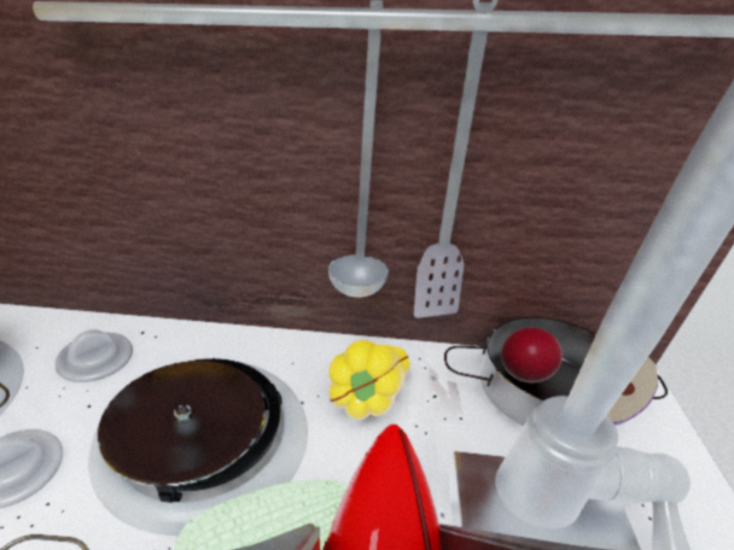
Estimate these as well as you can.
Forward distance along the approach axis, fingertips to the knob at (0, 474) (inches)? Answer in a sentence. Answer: The knob at (0, 474) is 5.5 inches ahead.
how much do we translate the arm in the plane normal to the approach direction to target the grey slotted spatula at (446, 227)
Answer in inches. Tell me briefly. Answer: 2.7 inches right and 0.7 inches up, then it's aligned.
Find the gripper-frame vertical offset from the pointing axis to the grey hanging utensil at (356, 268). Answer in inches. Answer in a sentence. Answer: The up/down offset of the grey hanging utensil at (356, 268) from the tool axis, in the gripper's frame, is 0.6 inches down.
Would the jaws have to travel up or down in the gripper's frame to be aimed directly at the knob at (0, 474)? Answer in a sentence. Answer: For pointing at the knob at (0, 474), the required vertical shift in the tool frame is down.
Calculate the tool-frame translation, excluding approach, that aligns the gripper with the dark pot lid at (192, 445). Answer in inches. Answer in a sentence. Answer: In gripper coordinates, pointing the fingers straight at the dark pot lid at (192, 445) calls for a shift of 3.1 inches left and 3.4 inches down.
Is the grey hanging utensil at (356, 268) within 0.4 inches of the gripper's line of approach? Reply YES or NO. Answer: NO
